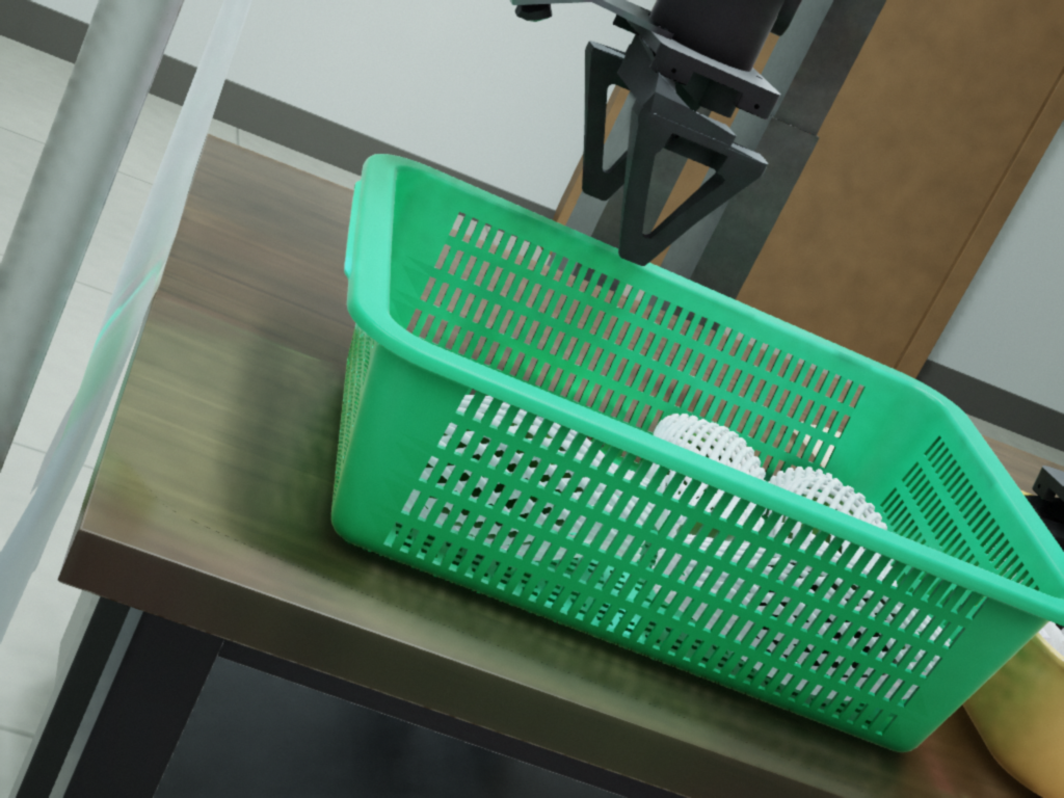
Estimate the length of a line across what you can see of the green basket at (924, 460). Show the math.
Real span ≈ 31.3 cm
Edges: (352, 339), (1036, 632)
Apparent span = √((1036 - 352)² + (632 - 339)²) = 744 px
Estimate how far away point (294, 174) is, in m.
1.215
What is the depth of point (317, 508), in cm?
79.0
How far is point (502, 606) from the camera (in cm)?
78.5
